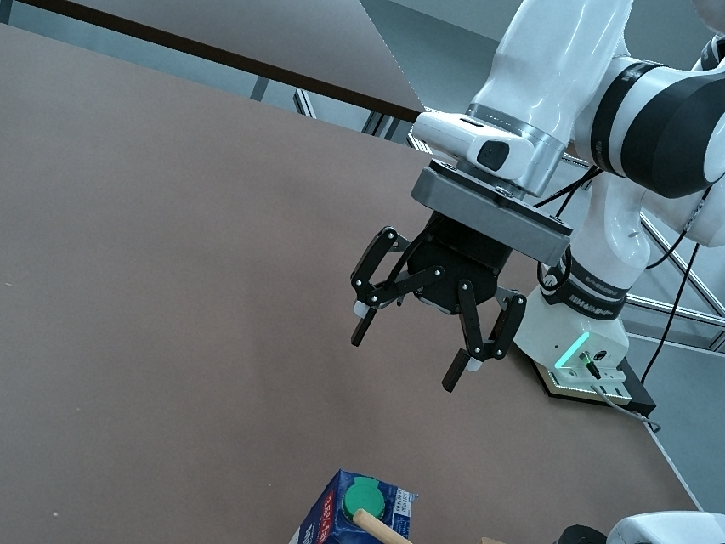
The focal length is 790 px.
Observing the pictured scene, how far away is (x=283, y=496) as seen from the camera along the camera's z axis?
87.3cm

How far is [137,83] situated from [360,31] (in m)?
1.048

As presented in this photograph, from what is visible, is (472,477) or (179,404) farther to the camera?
(472,477)

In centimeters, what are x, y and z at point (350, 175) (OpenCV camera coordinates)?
(-2.4, -19.3, 158.2)

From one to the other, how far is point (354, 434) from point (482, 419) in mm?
229

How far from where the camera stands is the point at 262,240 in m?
1.261

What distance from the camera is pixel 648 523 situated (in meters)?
0.312

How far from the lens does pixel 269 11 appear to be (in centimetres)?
217.8

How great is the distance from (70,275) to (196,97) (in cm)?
66.6

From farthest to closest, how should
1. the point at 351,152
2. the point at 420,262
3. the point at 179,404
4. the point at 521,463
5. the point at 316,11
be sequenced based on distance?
1. the point at 316,11
2. the point at 351,152
3. the point at 521,463
4. the point at 179,404
5. the point at 420,262

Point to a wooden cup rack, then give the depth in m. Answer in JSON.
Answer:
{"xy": [376, 527], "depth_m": 0.436}

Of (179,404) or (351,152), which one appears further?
(351,152)

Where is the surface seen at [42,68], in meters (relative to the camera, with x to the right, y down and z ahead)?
(-0.571, -0.364, 1.396)

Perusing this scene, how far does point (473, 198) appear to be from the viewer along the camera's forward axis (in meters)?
0.583

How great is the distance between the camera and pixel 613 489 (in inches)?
44.92

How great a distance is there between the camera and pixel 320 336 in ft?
3.703

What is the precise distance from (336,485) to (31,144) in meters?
0.813

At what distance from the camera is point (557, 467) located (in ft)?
3.688
